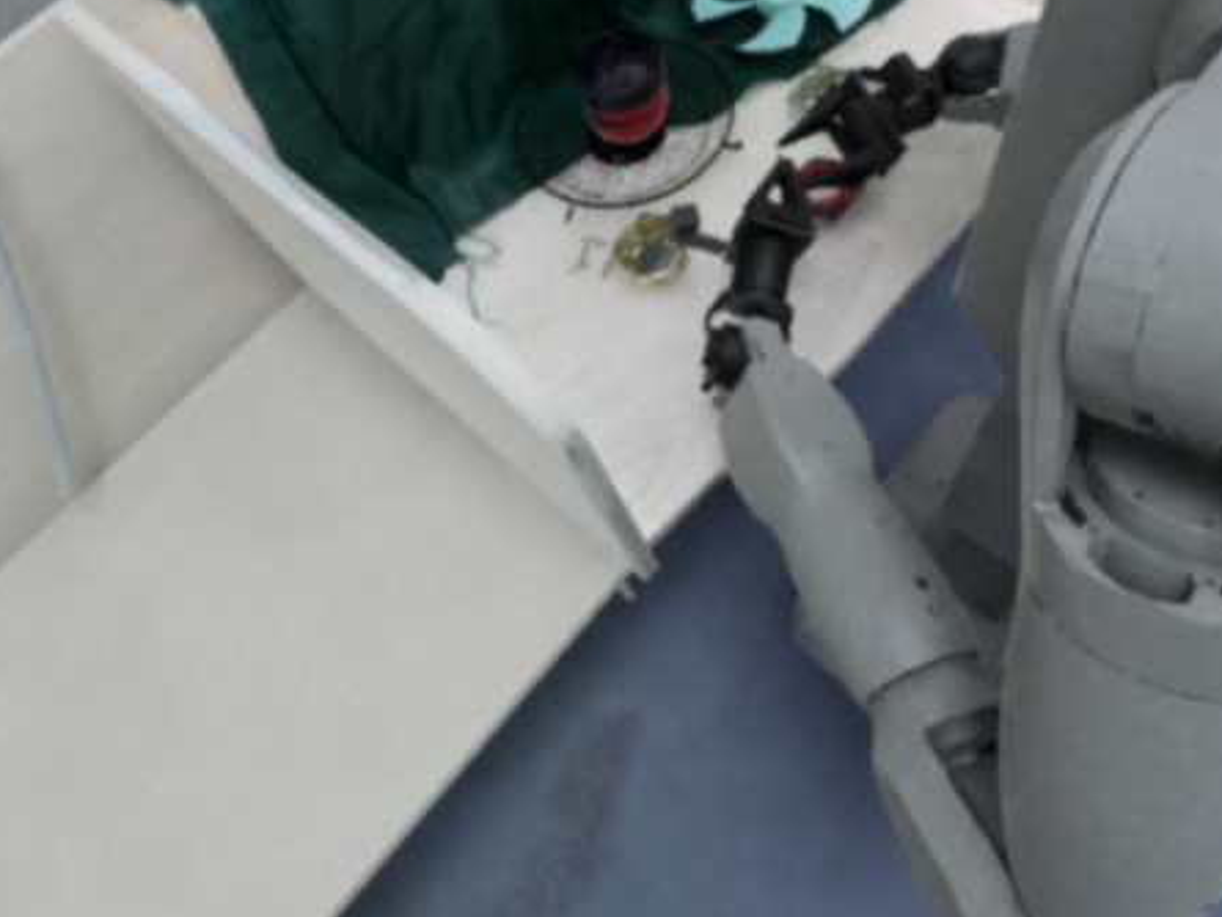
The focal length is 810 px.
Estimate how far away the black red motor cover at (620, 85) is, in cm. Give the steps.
True span: about 14.6 cm
Edges: (612, 30), (629, 142)
Span in pixels = sqrt((629 - 612)^2 + (142 - 30)^2) = 113 px
Depth = focal length * true span / span in pixels = 810 * 14.6 / 113 = 104.7 cm
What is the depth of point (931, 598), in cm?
57.2
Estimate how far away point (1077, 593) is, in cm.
30.7
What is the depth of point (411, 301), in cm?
49.7
